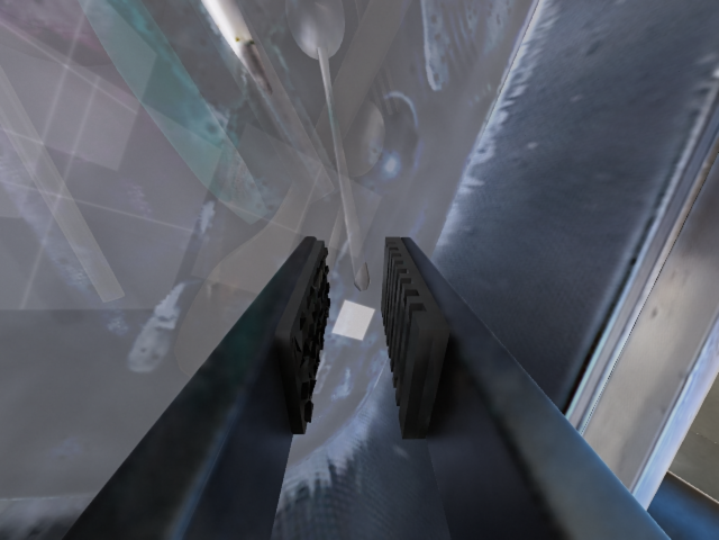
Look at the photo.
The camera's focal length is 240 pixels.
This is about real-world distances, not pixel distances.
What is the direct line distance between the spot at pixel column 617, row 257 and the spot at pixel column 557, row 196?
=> 33 millimeters
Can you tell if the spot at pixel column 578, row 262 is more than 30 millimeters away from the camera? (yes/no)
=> Yes
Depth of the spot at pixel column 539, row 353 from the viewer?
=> 83 millimeters
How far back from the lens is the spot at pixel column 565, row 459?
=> 17 millimeters
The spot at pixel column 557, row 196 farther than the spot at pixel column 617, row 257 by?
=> 21 millimeters
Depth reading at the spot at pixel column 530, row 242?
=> 98 millimeters
